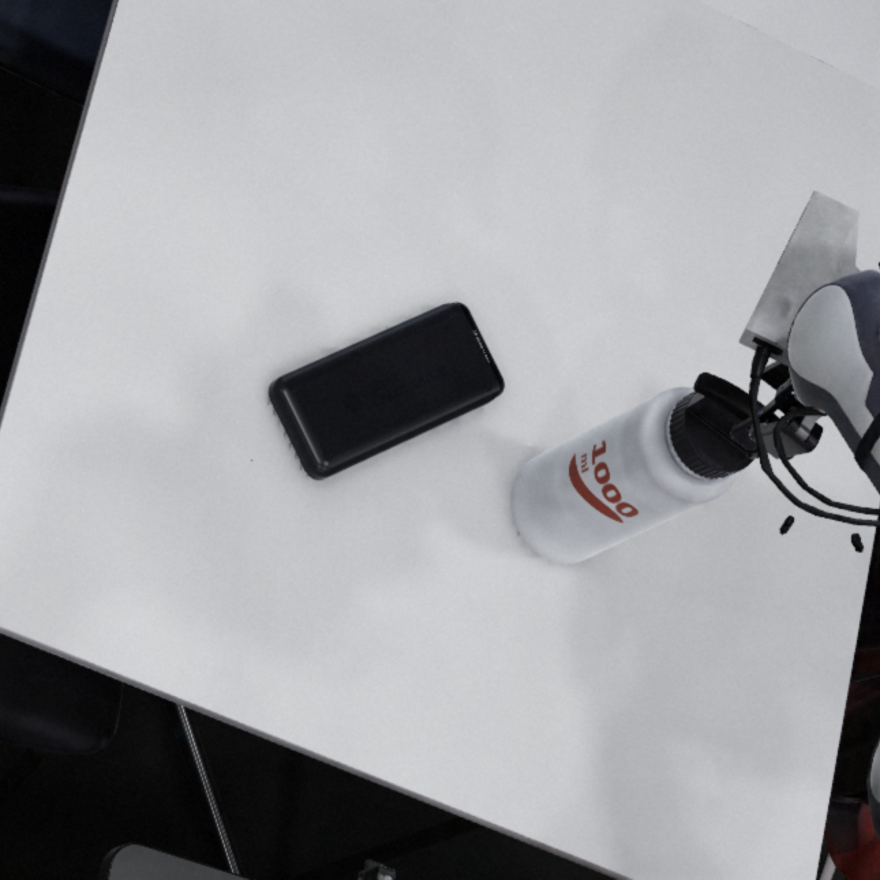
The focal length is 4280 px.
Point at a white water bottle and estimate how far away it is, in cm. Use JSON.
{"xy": [587, 479], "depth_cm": 328.3}
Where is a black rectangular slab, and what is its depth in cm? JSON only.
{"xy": [412, 390], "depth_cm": 334.4}
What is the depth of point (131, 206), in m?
3.30
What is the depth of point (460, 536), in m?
3.35
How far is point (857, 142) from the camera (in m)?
3.66
